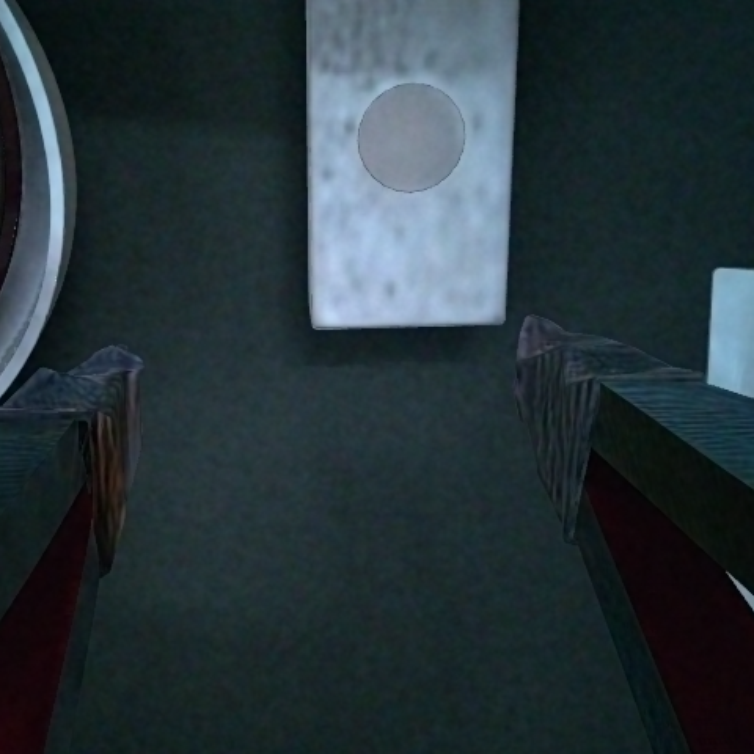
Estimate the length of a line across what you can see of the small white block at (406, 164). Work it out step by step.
Real size ≈ 3.7 cm
Endpoints: (307, 164), (511, 164)
Size in pixels = 511 − 307 = 204 px
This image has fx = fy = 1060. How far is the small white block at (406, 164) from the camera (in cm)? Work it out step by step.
Depth = focal length × real size / size in pixels = 1060 × 3.7 / 204 = 19.2 cm
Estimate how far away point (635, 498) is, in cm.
12.6
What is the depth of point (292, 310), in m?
0.222
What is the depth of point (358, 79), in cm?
18.8
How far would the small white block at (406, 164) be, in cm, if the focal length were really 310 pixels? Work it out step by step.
Depth = focal length × real size / size in pixels = 310 × 3.7 / 204 = 5.6 cm
